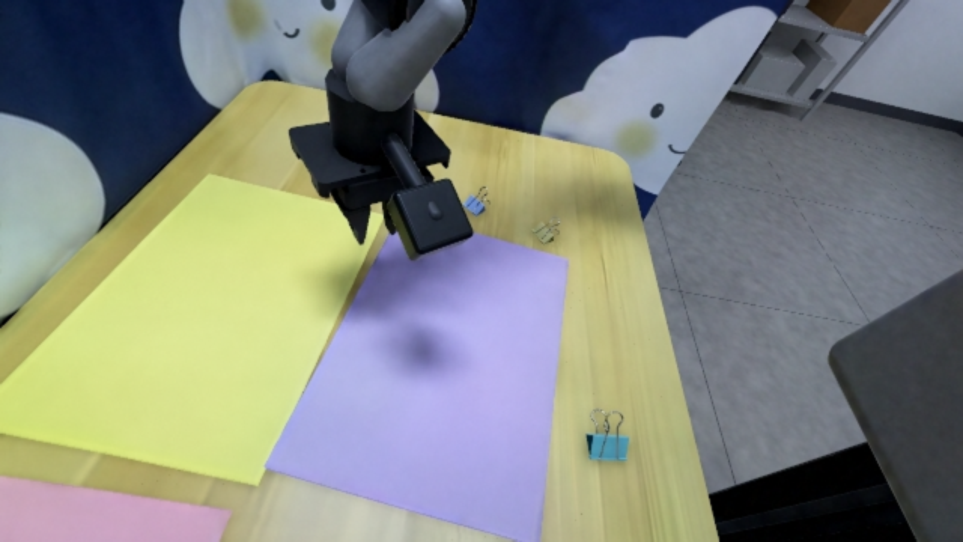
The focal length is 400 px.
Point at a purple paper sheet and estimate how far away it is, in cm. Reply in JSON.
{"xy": [404, 416], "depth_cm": 33.6}
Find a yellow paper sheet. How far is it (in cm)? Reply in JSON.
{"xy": [170, 363], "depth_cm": 33.1}
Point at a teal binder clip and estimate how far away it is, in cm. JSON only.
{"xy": [604, 452], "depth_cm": 34.0}
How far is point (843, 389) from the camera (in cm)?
32.4
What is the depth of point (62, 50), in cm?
34.4
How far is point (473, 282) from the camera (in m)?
0.438
